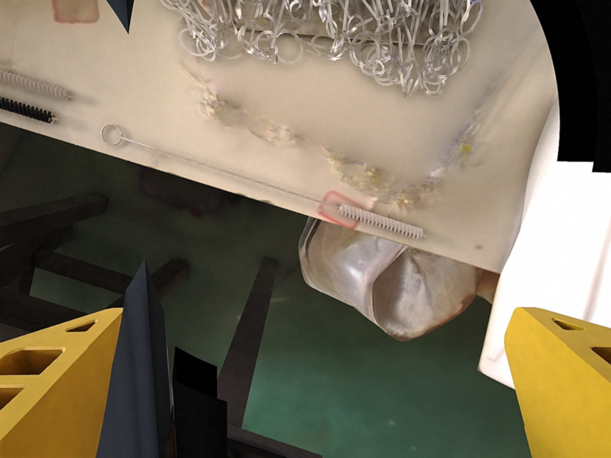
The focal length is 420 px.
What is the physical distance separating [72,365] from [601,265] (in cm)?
37.4

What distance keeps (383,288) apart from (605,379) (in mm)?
586

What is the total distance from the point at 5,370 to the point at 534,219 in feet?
1.23

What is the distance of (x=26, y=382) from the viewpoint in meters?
0.07

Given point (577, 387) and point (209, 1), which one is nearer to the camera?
point (577, 387)

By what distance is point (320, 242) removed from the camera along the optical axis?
0.64m

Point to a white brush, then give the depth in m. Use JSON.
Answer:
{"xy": [385, 222], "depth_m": 0.362}

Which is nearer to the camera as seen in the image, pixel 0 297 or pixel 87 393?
pixel 87 393

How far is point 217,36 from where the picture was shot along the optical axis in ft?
1.08

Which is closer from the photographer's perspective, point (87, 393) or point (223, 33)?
point (87, 393)

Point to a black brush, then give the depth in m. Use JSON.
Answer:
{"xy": [37, 111], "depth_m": 0.343}

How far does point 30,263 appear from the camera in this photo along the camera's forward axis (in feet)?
2.94

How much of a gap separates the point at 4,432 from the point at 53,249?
1.09 meters

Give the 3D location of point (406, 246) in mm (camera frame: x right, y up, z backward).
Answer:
(130, -23, -532)

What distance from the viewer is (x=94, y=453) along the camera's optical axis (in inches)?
3.37

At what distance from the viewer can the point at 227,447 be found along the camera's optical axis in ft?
1.29

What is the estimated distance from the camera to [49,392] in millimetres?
70

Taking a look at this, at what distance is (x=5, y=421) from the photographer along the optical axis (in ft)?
0.20

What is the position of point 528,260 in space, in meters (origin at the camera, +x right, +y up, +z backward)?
(0.193, -0.028, -0.361)
